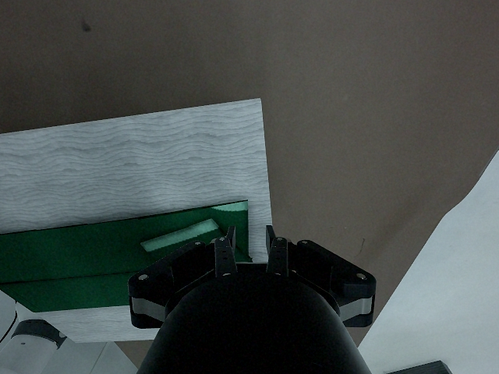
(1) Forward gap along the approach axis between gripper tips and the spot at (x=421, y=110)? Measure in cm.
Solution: 6.5
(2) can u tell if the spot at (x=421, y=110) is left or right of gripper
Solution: right
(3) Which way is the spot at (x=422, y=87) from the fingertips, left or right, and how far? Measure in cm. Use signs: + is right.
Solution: +20.7
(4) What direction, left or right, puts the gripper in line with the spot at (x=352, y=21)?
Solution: right
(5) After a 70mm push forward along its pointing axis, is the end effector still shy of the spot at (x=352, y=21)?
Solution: No
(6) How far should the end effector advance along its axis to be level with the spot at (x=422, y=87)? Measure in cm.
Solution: 5.5
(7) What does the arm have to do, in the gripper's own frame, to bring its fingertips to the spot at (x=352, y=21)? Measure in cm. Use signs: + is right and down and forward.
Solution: +10.6, -22.0, +3.1
